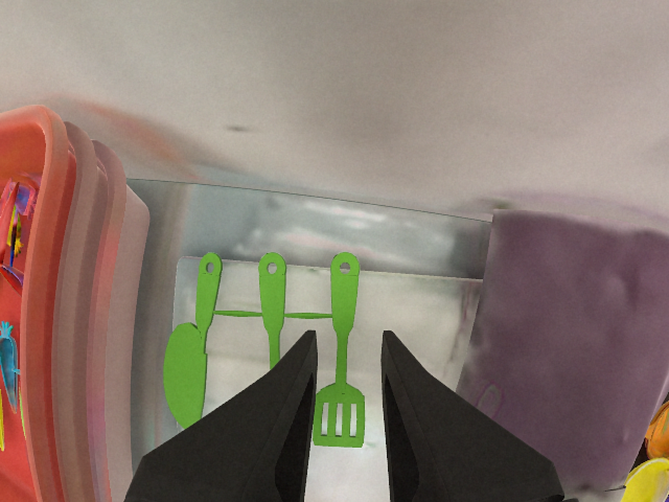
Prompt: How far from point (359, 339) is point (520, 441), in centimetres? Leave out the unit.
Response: 8.2

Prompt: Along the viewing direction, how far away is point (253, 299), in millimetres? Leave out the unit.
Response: 128

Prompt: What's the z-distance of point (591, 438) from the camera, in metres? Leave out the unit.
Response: 0.079

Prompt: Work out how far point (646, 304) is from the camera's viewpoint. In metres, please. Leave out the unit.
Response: 0.078

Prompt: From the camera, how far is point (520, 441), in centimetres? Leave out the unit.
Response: 4.5

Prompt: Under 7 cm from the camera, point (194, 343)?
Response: no

